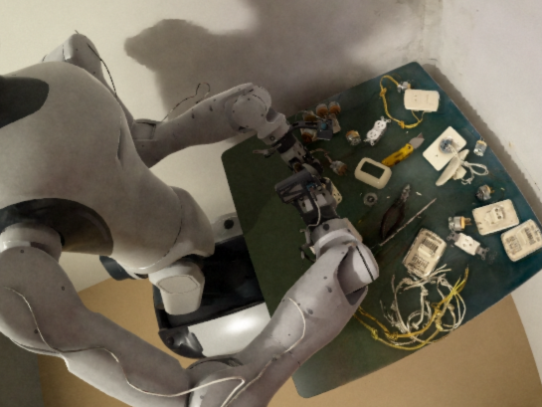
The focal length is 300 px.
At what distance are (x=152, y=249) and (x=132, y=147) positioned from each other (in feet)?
0.70

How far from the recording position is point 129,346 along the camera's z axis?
0.30 m

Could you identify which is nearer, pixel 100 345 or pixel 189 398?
pixel 100 345

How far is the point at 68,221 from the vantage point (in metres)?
0.34

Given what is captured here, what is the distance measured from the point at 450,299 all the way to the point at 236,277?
0.90m

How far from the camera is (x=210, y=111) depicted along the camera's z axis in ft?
2.10

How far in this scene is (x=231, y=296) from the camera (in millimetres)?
1186

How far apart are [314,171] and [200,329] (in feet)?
2.84

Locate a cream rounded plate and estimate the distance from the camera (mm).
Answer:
[523, 241], 526 mm

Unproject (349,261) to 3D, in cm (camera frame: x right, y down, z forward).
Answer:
(13.5, 10.0, 49.7)

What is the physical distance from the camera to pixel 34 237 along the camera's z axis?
28.8cm

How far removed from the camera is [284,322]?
16.42 inches

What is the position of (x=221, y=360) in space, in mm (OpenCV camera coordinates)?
(-78, 239, 408)

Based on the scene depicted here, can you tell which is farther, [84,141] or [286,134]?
[286,134]

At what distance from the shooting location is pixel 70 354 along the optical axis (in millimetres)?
256

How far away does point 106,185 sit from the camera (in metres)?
0.38

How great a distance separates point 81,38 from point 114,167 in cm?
34.1

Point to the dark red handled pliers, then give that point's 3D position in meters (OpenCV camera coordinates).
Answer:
(392, 230), at (0.295, 0.066, 0.685)

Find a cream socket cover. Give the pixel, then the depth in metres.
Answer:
(362,177), 0.764 metres
